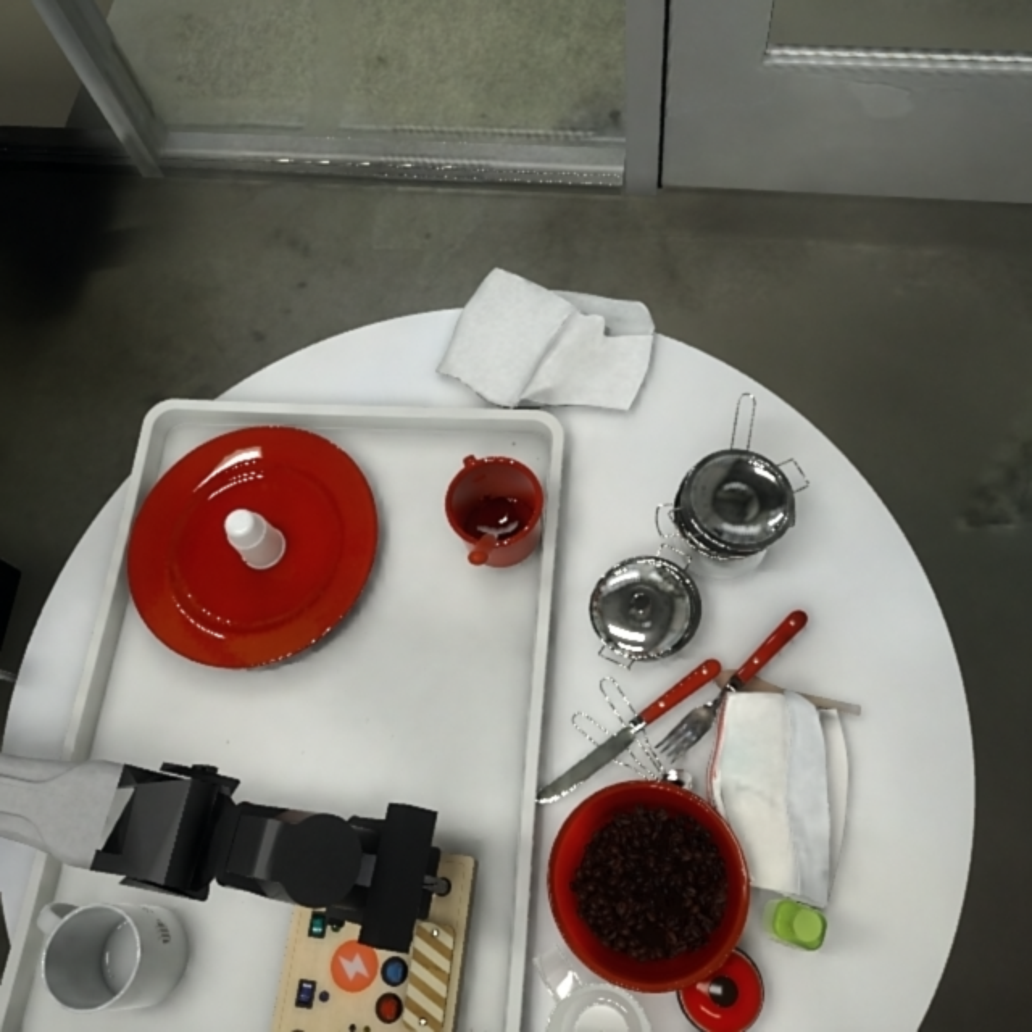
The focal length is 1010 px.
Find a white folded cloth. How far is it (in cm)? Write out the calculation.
Pixel: (495, 334)
Endpoints: (454, 326), (646, 372)
Apparent span = √((646 - 454)² + (372 - 326)²) = 197 px
Actual span ≈ 21.2 cm
Depth = focal length × actual span / apparent span = 1010 × 21.2 / 197 = 108.7 cm
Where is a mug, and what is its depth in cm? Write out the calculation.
Pixel: (112, 947)
Endpoints: (41, 958), (188, 958)
Apparent span = 188 - 41 = 147 px
Actual span ≈ 12.1 cm
Depth = focal length × actual span / apparent span = 1010 × 12.1 / 147 = 83.1 cm
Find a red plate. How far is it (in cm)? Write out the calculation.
Pixel: (215, 624)
Endpoints: (129, 547), (376, 547)
Apparent span = 376 - 129 = 247 px
Actual span ≈ 25.7 cm
Depth = focal length × actual span / apparent span = 1010 × 25.7 / 247 = 105.1 cm
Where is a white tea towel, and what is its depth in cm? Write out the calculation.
Pixel: (774, 776)
Endpoints: (767, 889), (785, 690)
Apparent span = √((785 - 767)² + (889 - 690)²) = 200 px
Actual span ≈ 16.8 cm
Depth = focal length × actual span / apparent span = 1010 × 16.8 / 200 = 84.8 cm
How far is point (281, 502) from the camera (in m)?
1.039
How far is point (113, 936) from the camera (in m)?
0.889
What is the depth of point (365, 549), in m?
0.987
